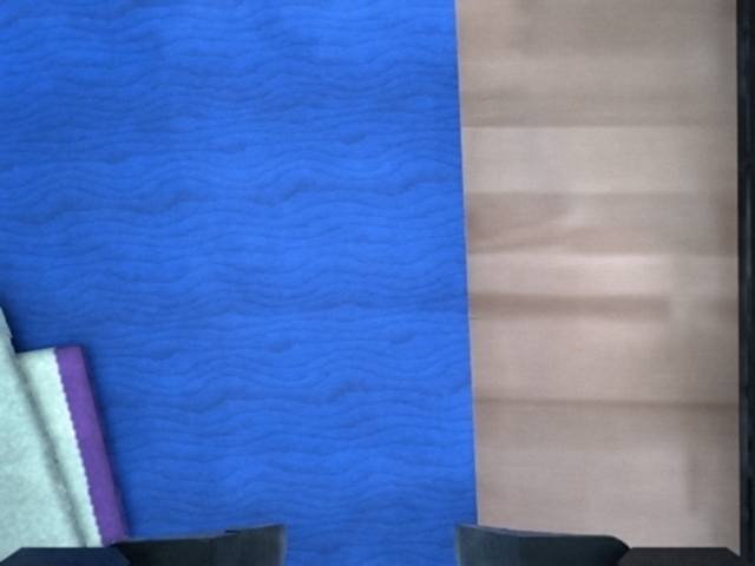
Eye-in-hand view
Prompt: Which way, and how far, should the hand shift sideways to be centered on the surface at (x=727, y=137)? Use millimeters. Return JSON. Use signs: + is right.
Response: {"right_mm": 236}

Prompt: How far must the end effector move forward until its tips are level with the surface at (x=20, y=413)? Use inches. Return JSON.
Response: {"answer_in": 2.7}

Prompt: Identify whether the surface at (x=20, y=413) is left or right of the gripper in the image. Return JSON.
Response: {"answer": "left"}

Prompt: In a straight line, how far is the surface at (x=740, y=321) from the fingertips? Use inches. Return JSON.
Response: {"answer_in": 11.4}

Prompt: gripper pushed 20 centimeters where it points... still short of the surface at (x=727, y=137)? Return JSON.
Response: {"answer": false}

